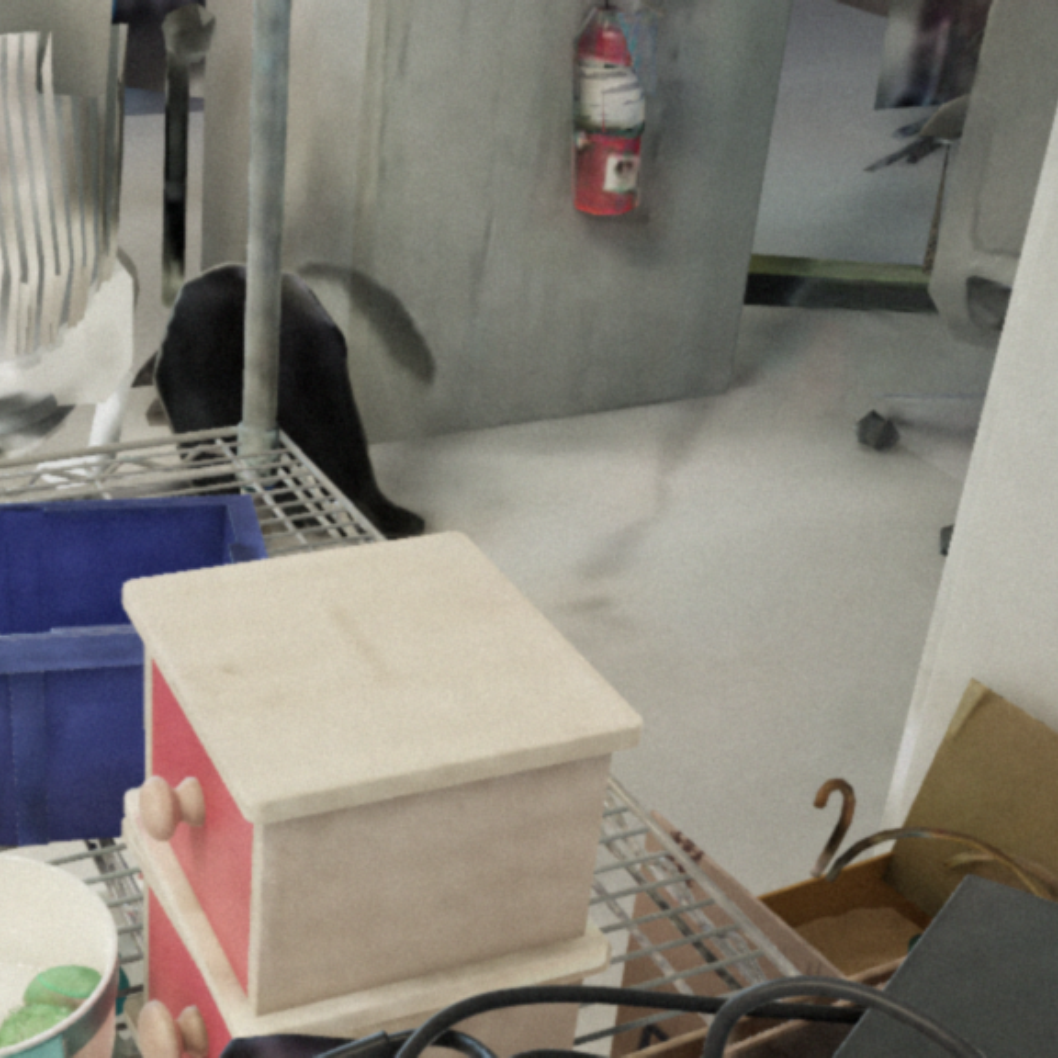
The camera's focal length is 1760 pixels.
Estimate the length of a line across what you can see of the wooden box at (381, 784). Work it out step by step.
True size ≈ 18.5 cm
Edge pixels: (128, 822), (635, 746)
Apparent size = √((635 − 128)² + (822 − 746)²) = 513 px
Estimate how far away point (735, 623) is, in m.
2.522
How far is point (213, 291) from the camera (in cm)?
265.2
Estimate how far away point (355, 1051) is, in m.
0.446
